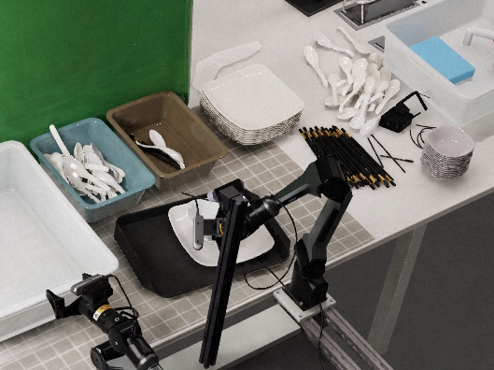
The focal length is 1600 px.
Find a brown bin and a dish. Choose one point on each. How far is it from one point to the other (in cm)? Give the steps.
Brown bin: pixel (193, 135), depth: about 442.5 cm
Dish: pixel (454, 135), depth: about 449.6 cm
Gap across the image: about 73.1 cm
Depth gap = 449.6 - 442.5 = 7.1 cm
Total distance = sqrt(gap across the image^2 + depth gap^2) = sqrt(73.1^2 + 7.1^2) = 73.4 cm
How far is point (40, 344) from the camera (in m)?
3.884
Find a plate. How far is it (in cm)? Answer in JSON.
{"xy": [254, 94], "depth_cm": 455.5}
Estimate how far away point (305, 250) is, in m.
4.019
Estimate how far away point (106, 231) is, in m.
4.187
